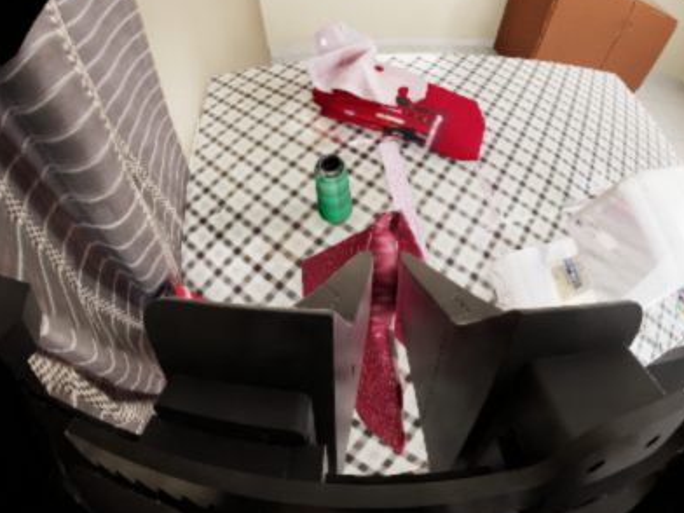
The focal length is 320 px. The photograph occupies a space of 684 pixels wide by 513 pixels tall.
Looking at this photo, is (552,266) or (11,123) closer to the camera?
(11,123)

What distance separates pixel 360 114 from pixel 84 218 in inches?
17.76

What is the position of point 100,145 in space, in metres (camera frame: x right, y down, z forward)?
(-0.152, -0.064, 0.153)

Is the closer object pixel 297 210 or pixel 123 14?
pixel 123 14

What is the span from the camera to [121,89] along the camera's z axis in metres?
0.290

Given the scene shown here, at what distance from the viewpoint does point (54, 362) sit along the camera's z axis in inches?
6.62

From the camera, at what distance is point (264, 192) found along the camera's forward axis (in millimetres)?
488

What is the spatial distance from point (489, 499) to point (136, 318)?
39.1 cm

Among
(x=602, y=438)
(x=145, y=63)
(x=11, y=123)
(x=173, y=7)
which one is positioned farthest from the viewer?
(x=173, y=7)

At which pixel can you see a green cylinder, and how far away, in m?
(334, 208), 0.418 m

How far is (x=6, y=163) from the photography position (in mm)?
138

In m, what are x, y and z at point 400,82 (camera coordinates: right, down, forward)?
(0.104, -0.312, 0.515)

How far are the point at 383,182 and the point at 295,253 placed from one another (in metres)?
0.175

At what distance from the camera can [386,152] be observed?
20.01 inches

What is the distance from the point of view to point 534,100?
0.573 meters

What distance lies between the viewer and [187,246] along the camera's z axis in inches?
17.94

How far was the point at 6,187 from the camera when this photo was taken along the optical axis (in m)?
0.142
